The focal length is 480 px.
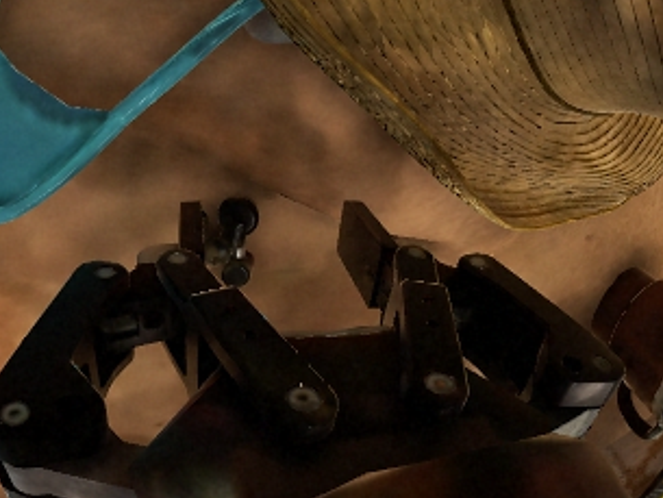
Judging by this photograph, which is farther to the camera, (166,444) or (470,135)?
(470,135)

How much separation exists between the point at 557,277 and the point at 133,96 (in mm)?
259

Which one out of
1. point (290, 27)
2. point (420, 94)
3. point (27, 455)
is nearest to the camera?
point (27, 455)

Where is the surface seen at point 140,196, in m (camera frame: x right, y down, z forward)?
(-0.078, -0.022, 0.187)

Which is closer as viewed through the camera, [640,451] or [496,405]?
[496,405]

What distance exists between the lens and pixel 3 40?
13.1cm

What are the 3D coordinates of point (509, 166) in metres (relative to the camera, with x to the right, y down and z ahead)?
(0.077, -0.033, 0.197)

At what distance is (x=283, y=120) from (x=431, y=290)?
0.287ft

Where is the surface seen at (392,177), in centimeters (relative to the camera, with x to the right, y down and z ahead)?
(2.4, -2.8, 18.9)

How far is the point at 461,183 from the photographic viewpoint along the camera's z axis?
0.159 meters

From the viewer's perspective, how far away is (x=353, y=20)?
137mm

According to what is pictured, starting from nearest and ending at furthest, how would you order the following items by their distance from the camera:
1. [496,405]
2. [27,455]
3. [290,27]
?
[27,455]
[496,405]
[290,27]

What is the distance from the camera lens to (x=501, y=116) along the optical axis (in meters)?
0.162

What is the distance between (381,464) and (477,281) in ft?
0.233

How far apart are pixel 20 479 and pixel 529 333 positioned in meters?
0.119

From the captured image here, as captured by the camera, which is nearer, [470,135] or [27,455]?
[27,455]

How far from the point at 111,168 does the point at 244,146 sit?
0.056m

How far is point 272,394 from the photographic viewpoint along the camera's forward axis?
76mm

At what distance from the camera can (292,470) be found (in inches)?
2.78

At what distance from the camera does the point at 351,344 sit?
4.04 inches

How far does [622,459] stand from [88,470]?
617 mm

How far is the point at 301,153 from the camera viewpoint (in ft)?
0.578

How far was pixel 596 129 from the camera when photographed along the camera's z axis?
19.6 cm
